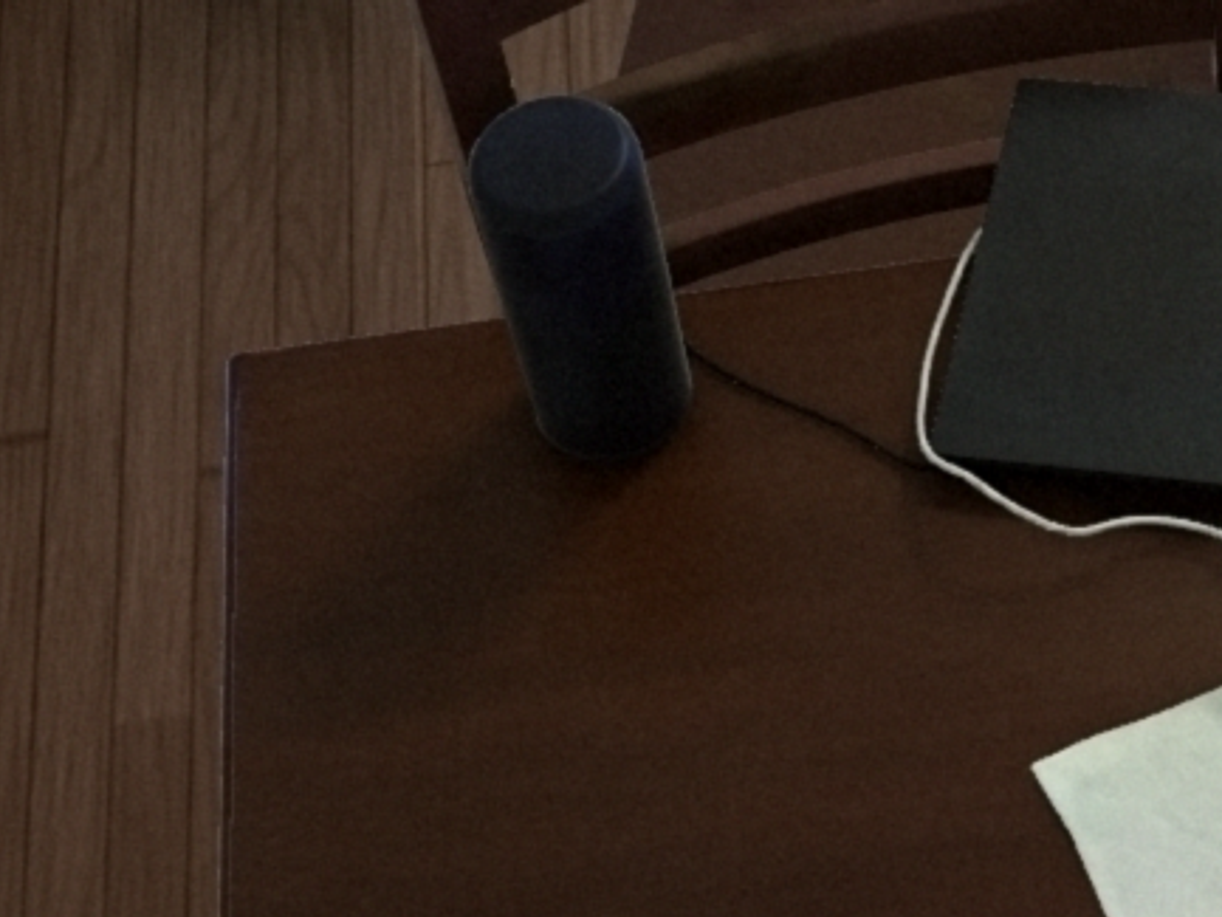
Width of the dark cylinder speaker at [608, 317] greater than 0.04m? (Y/N)

Y

What's the camera depth reading for the black laptop at [1186, 348], in m?

1.8

camera to the dark cylinder speaker at [608, 317] distance pls
Give it in m.

1.8

